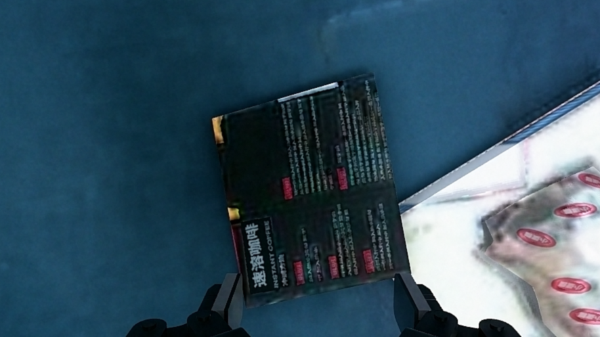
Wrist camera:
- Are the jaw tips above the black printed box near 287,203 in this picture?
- No.
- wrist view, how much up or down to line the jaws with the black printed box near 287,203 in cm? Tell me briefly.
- Just 1.6 centimetres up.
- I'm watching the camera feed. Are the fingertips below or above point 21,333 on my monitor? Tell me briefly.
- In the photo, the fingertips are above point 21,333.
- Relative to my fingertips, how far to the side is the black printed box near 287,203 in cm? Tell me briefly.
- From here, 1.8 centimetres left.
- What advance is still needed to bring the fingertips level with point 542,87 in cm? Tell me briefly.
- 12.0 centimetres more.
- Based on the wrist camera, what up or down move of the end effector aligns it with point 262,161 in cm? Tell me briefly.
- 4.5 centimetres up in the tool frame.
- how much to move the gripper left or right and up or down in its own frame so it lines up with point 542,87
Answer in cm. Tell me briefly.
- Shift 16.5 centimetres right and 9.5 centimetres up.
